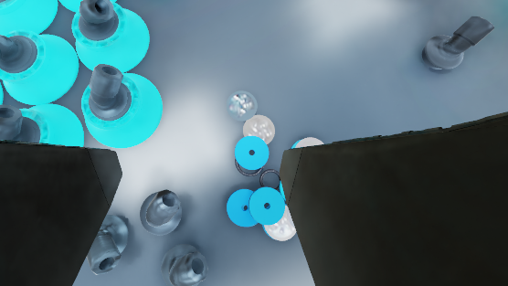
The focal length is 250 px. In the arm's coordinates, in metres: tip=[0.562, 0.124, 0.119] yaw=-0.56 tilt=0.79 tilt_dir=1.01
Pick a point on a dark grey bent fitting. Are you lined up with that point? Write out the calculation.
Dark grey bent fitting: at (440, 47)
Where the gripper would land if lowered vertically: (209, 161)
Error right in the picture ≈ 0.184 m
Error up in the picture ≈ 0.091 m
Picture right, in the arm's axes = (cos(yaw), sin(yaw)) = (cos(-0.56), sin(-0.56)) = (0.847, -0.531)
Picture up, in the arm's axes = (-sin(yaw), cos(yaw)) = (0.531, 0.847)
Move = error right × picture right + error up × picture up = 0.184 × (0.847, -0.531) + 0.091 × (0.531, 0.847) = (0.204, -0.021) m
Goal = tip + move = (0.562, 0.124) + (0.204, -0.021) = (0.766, 0.103) m
Distance to move = √(0.204² + (-0.021)²) = 0.205 m
Lined up (within 0.02 m)? 0.205 ≥ 0.02, so no
